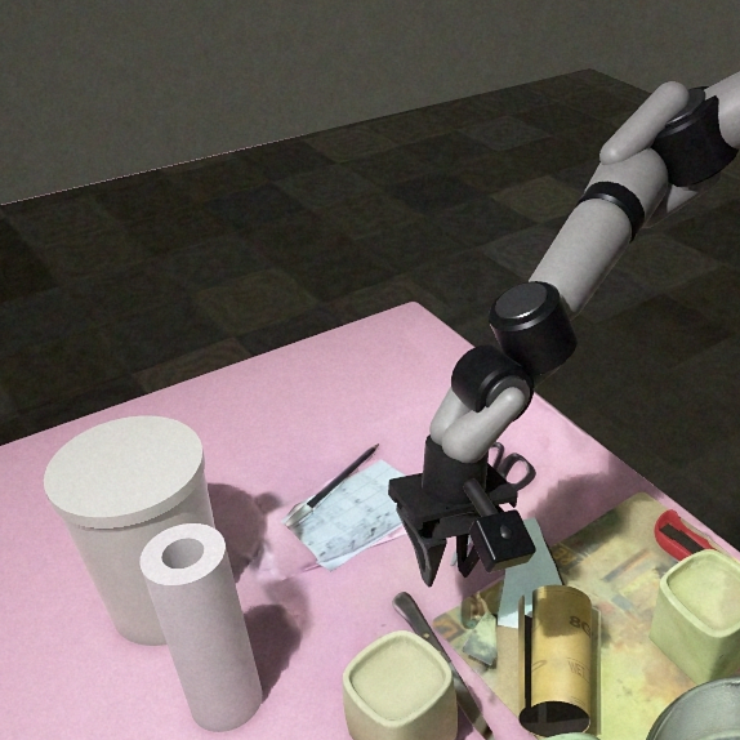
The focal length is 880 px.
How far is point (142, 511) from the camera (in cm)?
78.7
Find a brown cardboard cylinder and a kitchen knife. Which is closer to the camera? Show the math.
Brown cardboard cylinder: pixel (560, 677), depth ≈ 81.5 cm
Kitchen knife: pixel (400, 600), depth ≈ 94.9 cm
Compare the depths: 81.5 < 94.9
Closer to the camera: brown cardboard cylinder
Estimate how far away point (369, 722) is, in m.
0.755
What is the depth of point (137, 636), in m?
0.901
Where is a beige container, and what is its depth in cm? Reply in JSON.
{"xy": [414, 713], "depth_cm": 74.8}
